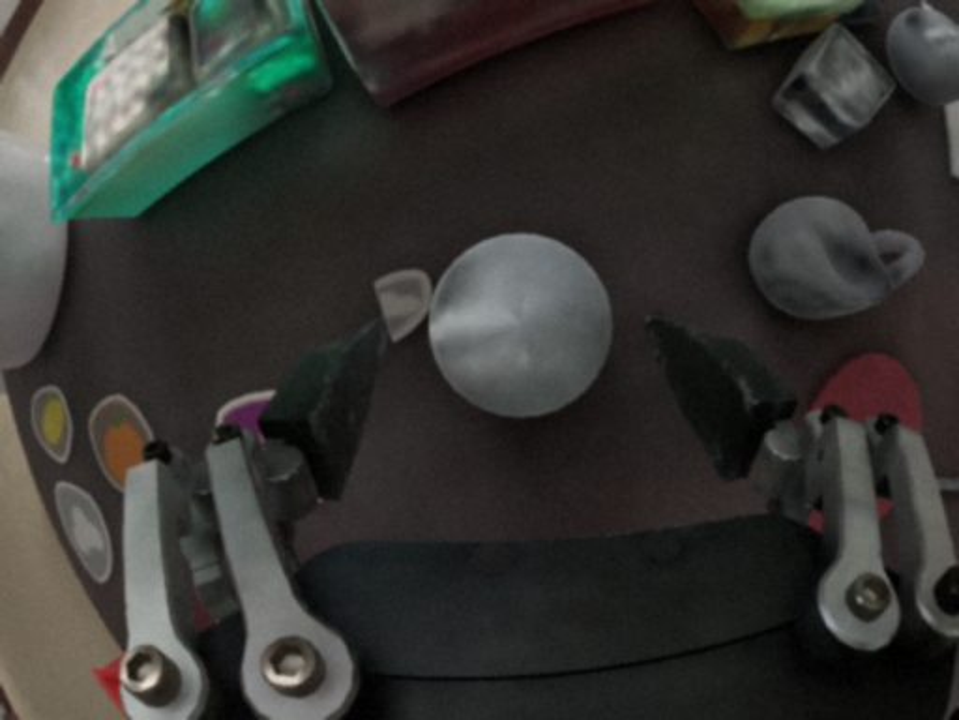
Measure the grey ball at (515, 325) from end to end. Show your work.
Actual size ≈ 5.2 cm
Edge pixels: (429, 325), (612, 325)
Size in pixels = 612 - 429 = 183 px
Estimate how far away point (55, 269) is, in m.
0.17
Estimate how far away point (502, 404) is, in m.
0.12
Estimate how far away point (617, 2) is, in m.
0.14
